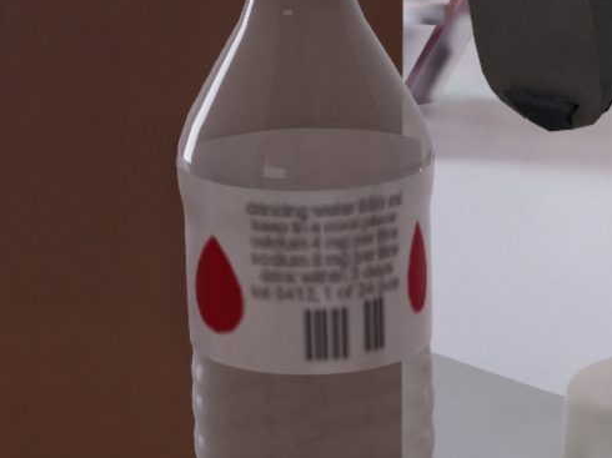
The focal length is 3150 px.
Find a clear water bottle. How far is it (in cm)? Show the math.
Pixel: (337, 401)
Edge pixels: (193, 350), (430, 347)
Span in the image = sqrt((430 - 193)^2 + (350 - 347)^2) = 237 px
Real span ≈ 6.5 cm
Depth = focal length * real span / span in the image = 3150 * 6.5 / 237 = 86.4 cm
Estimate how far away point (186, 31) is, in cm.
88.9
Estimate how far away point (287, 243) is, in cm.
82.6
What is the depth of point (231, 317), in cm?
84.0
